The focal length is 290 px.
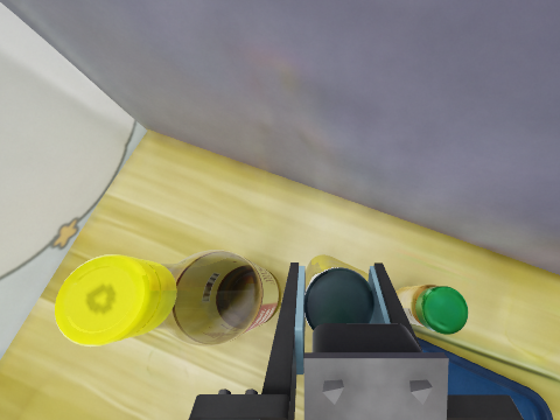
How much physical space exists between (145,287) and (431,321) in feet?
0.67

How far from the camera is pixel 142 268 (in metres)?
0.10

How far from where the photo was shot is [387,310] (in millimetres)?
112

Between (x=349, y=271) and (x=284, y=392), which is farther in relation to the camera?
(x=349, y=271)

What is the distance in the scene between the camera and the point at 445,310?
21.0 centimetres

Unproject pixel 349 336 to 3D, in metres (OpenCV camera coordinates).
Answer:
(0.016, 0.029, 0.063)

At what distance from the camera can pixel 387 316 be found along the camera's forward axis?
110 millimetres

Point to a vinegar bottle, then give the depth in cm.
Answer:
(203, 296), 14.0 cm

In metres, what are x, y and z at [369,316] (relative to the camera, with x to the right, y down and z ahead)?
(0.039, 0.047, 0.122)

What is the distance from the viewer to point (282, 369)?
94mm

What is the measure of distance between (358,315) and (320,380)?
2.95 inches

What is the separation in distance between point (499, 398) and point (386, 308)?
0.147 ft

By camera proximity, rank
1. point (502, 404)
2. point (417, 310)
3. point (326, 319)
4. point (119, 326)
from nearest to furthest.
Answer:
point (502, 404) → point (119, 326) → point (326, 319) → point (417, 310)

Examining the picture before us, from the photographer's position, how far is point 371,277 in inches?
5.23

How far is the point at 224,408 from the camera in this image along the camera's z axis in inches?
3.23

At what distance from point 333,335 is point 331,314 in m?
0.06

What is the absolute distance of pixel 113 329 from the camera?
9.5 centimetres

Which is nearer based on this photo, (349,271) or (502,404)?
(502,404)
